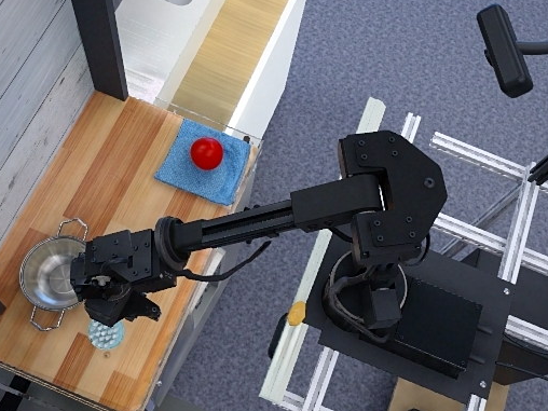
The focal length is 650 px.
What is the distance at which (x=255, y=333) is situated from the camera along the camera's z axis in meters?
1.44

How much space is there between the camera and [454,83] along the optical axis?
1.74 meters

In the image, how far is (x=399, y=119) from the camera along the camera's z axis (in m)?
1.68

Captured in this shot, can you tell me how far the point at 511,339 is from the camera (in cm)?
82.8

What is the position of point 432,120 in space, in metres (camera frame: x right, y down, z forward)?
(0.408, -0.220, 1.692)

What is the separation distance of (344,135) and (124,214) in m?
0.88

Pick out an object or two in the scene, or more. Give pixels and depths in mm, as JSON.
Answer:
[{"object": "silver wok", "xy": [50, 279], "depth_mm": 828}, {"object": "white cabinet", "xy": [287, 28], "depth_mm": 1221}]

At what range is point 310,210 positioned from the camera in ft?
1.70

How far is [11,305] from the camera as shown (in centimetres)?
81.2

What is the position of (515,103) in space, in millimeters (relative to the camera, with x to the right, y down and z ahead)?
(639, -272, 1742)

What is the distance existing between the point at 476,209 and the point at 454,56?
44.5 cm

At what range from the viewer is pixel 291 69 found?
1.70m

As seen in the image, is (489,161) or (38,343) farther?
(489,161)

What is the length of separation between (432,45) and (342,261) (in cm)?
116.2

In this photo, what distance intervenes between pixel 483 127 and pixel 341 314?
43.38 inches

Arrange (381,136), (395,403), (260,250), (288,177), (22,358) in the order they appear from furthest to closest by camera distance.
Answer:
1. (288,177)
2. (395,403)
3. (22,358)
4. (260,250)
5. (381,136)

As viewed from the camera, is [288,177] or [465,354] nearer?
[465,354]

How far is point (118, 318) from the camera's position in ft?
2.26
